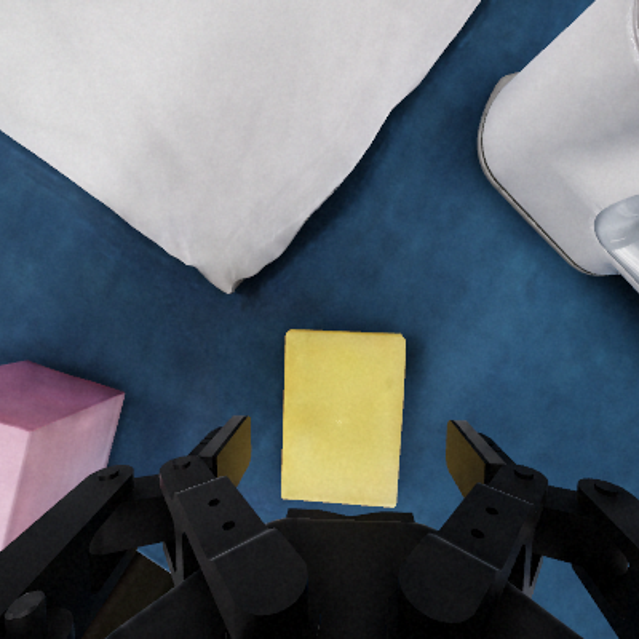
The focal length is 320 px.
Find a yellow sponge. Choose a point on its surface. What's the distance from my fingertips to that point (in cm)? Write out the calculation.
Where the fingertips would meet: at (347, 434), depth ≈ 14.6 cm
Yellow sponge: at (360, 449), depth ≈ 18.1 cm
Ahead = object depth − fingertip depth = 18.1 − 14.6 = 3.5 cm
Right of the fingertips ≈ 0.9 cm
Down from the fingertips ≈ 2.2 cm
Total distance = √(ahead² + right² + down²) = √(3.5² + 0.9² + 2.2²) = 4.2 cm
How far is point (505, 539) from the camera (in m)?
0.06
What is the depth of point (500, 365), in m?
0.20
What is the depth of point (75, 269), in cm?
20.6
